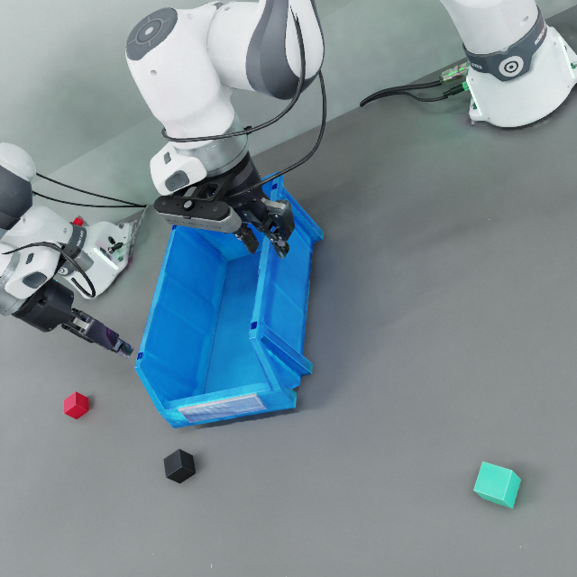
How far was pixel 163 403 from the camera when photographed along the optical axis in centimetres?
97.3

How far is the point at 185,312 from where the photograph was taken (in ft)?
3.52

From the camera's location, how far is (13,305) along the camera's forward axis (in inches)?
32.36

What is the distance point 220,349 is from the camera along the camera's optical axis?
42.90 inches

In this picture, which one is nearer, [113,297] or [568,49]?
[568,49]

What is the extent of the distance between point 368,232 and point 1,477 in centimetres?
94.3

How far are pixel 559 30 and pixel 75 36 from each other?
920 millimetres

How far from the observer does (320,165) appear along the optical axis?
1.23 meters

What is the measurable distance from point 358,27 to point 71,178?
0.82 meters

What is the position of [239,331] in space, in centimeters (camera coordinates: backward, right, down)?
(-108.7, -9.0, 7.9)

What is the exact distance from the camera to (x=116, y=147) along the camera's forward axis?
1.42 metres

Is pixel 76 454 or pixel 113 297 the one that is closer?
pixel 76 454

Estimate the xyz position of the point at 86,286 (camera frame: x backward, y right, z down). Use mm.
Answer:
(-1432, -490, -5)

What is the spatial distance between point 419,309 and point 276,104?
0.63m

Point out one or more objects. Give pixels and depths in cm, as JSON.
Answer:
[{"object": "green cube", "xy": [502, 486], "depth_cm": 65.8}, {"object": "red cube", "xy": [78, 407], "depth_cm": 121.1}, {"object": "black cube", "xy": [183, 461], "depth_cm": 95.9}]

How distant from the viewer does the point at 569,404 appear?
0.70m

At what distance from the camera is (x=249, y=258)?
118.6 cm

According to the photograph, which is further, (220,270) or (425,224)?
(220,270)
